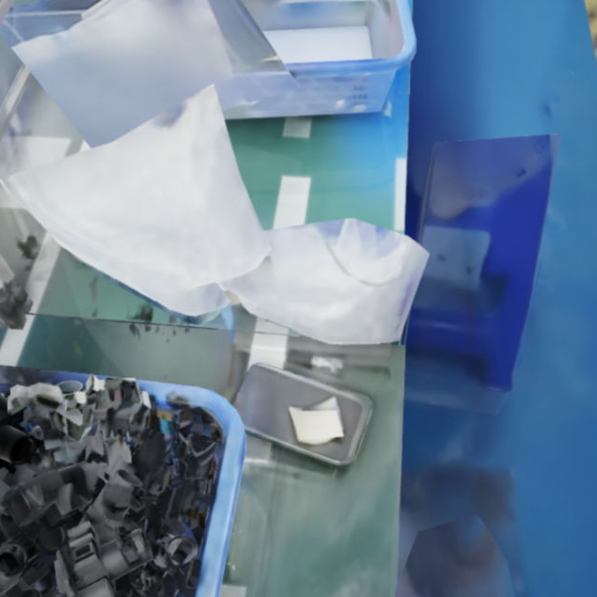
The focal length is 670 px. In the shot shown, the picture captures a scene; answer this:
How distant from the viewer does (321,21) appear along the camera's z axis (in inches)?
43.18

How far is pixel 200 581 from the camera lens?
0.543 m

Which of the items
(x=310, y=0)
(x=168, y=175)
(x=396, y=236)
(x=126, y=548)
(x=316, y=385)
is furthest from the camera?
(x=310, y=0)

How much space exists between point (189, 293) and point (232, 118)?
44.6cm

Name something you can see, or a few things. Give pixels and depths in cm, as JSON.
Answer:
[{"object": "dark grey moulding", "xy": [60, 489], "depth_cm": 53.6}]

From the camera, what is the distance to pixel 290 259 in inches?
26.08

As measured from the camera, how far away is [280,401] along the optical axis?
73.9 centimetres

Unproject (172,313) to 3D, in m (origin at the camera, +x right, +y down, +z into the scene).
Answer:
(-0.155, 0.019, 0.823)

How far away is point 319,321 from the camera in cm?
69.2

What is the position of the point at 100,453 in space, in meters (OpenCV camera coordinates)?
(-0.172, 0.135, 0.582)

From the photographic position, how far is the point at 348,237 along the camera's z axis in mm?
670

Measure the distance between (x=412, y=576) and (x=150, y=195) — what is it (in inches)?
29.53

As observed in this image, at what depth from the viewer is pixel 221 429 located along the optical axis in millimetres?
623

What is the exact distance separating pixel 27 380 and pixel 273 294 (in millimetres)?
249

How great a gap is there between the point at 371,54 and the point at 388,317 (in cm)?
52.6

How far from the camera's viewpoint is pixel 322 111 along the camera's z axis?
0.988 m

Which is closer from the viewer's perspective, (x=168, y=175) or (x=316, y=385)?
(x=168, y=175)

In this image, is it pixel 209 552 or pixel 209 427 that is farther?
pixel 209 427
